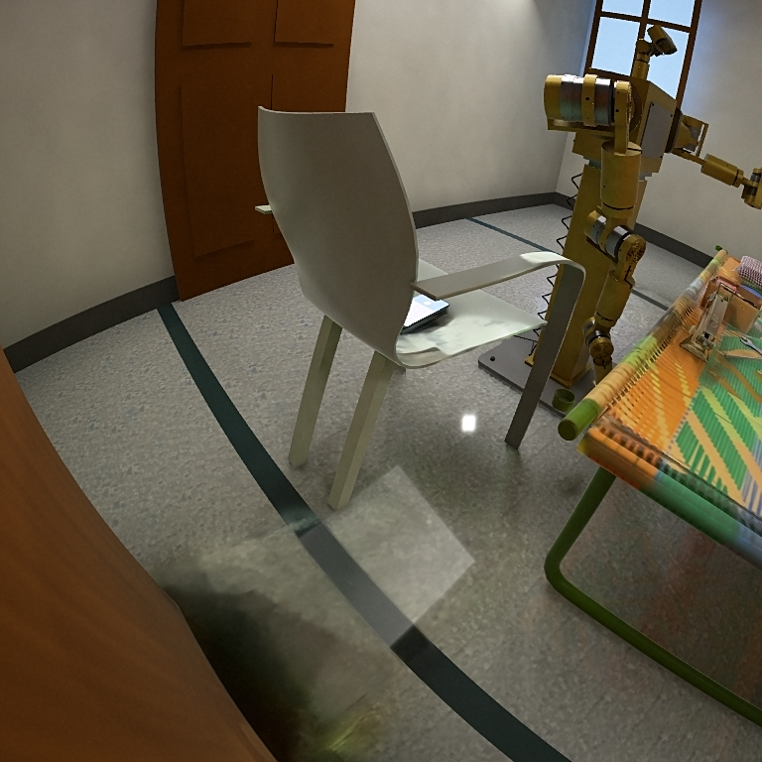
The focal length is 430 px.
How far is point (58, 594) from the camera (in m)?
0.215
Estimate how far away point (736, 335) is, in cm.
103.8
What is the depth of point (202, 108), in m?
1.236
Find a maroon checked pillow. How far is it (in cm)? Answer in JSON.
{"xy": [748, 267], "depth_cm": 145.3}
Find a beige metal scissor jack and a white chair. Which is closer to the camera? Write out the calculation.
Beige metal scissor jack: at (713, 320), depth ≈ 80.5 cm
White chair: at (332, 223), depth ≈ 58.3 cm
Depths: 58.3 < 80.5
Closer: white chair
